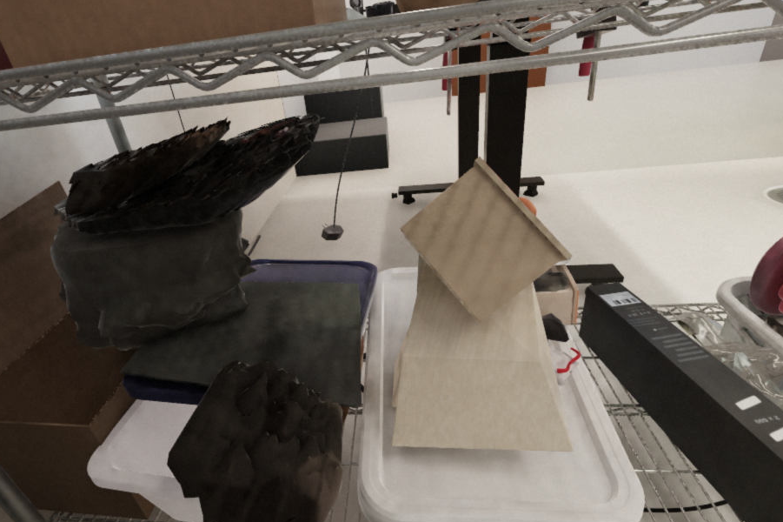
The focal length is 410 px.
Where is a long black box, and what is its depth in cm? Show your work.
Location: (713, 427)
Opposite edges: (675, 445), (746, 381)
Apparent size = sqrt((746 - 675)^2 + (445 - 381)^2) = 96 px
Actual size ≈ 13.3 cm
Depth = focal length * actual size / apparent size = 410 * 13.3 / 96 = 56.8 cm
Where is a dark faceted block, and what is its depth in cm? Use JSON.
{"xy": [240, 451], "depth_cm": 36.2}
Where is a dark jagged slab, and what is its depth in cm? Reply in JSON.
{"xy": [176, 151], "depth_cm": 55.8}
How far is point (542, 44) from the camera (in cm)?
21.3
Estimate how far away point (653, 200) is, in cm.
160.3
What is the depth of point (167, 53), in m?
0.229
